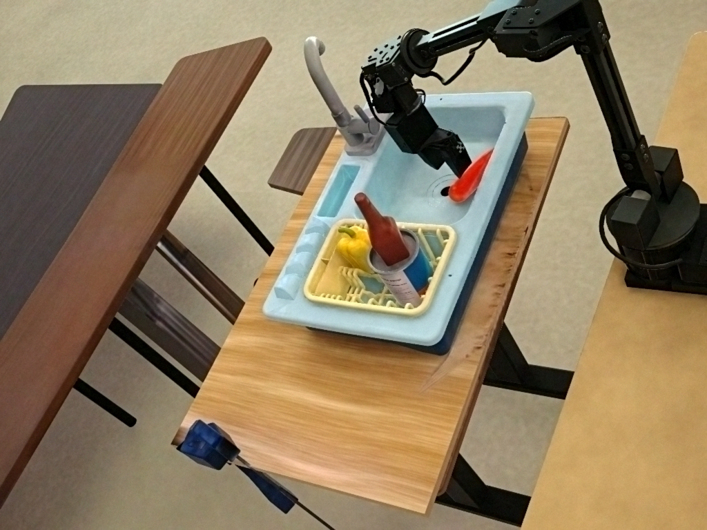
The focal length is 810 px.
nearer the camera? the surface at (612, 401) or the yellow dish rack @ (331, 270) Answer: The surface at (612, 401)
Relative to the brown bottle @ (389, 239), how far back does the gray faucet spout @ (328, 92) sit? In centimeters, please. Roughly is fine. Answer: 17 cm
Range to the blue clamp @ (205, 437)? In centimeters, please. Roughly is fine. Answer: 99 cm
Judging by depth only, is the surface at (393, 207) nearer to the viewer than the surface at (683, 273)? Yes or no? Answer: No
